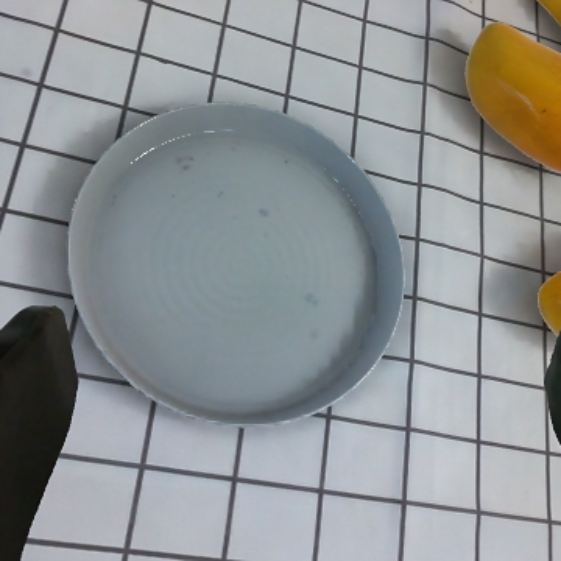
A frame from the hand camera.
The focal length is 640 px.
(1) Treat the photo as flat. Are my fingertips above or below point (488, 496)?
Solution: above
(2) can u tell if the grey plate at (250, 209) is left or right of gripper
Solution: left
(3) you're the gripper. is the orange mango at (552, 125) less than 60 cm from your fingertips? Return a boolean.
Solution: true
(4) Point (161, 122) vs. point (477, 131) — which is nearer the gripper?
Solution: point (161, 122)
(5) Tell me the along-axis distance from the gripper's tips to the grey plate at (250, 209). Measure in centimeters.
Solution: approximately 23 cm
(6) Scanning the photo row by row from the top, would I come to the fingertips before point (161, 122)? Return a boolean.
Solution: false
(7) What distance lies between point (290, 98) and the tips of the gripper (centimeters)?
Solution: approximately 31 cm
